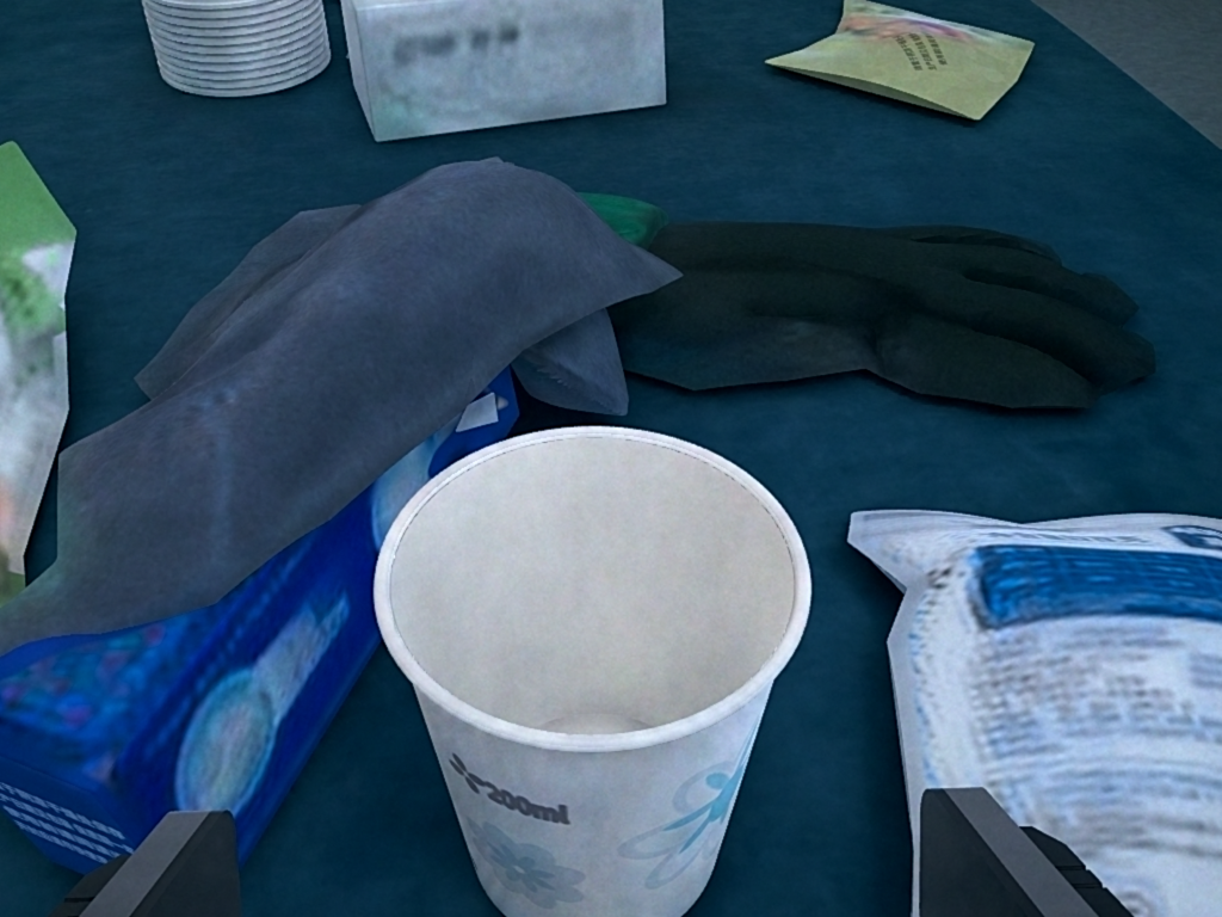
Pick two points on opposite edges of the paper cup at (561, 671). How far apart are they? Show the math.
True span ≈ 5.8 cm
Edge pixels: (403, 671), (780, 671)
Apparent span = 780 - 403 = 377 px
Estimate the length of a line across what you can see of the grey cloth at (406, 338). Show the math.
True span ≈ 15.8 cm
Edge pixels: (57, 499), (625, 238)
Apparent span = √((625 - 57)² + (499 - 238)²) = 625 px
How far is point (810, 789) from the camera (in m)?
0.26
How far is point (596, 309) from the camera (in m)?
0.30
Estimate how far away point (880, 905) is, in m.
0.24
